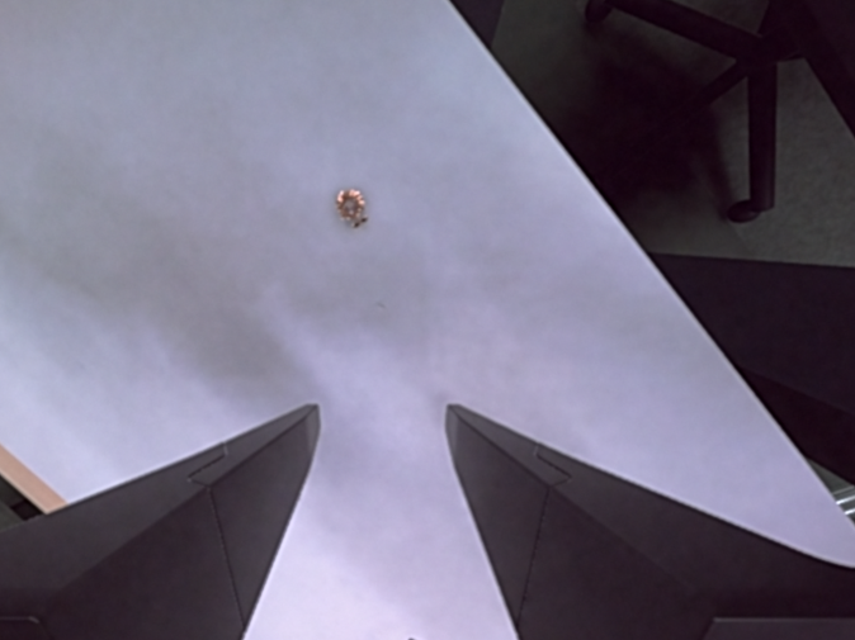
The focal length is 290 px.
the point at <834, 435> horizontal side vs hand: right
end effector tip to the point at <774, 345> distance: 0.418 metres
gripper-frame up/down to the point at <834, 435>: 0.104 metres down
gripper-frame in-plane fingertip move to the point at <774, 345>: 0.378 metres right; 0.047 metres down
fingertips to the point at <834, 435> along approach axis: 0.115 metres
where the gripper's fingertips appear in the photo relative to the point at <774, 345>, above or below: below
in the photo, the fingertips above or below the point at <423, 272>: below
